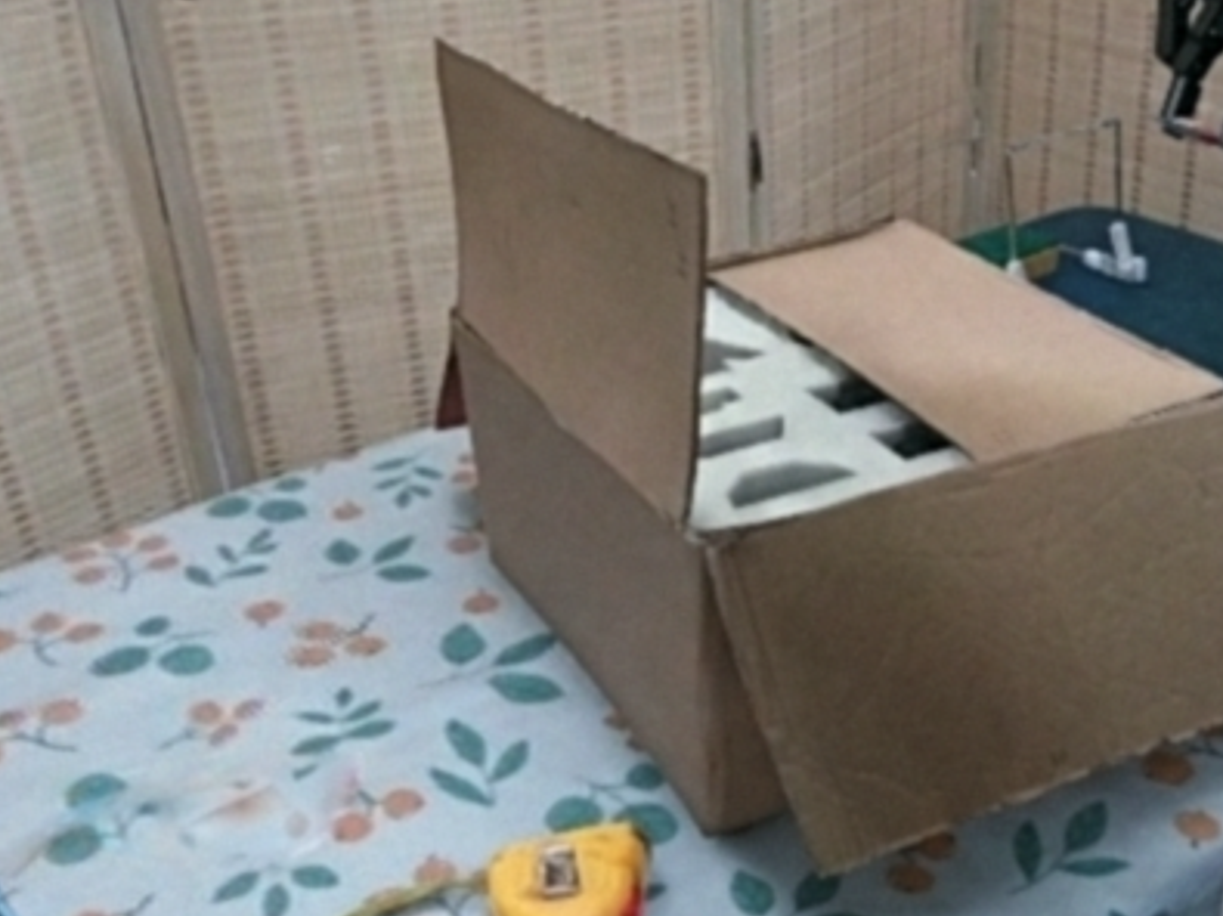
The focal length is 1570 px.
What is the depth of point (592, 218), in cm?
73.3
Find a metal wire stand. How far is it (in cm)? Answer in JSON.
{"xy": [1134, 273], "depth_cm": 146.4}
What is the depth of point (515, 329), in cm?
85.6
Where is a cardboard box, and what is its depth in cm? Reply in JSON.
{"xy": [849, 710], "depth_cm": 72.4}
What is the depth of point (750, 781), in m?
0.799
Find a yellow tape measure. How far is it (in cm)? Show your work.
Position in the image: (592, 880)
Endpoints: (492, 913), (647, 887)
Span in pixels = √((647 - 492)² + (913 - 887)²) = 157 px
Real span ≈ 7.4 cm
Distance from the camera = focal length × real span / span in pixels = 1570 × 7.4 / 157 = 74.0 cm
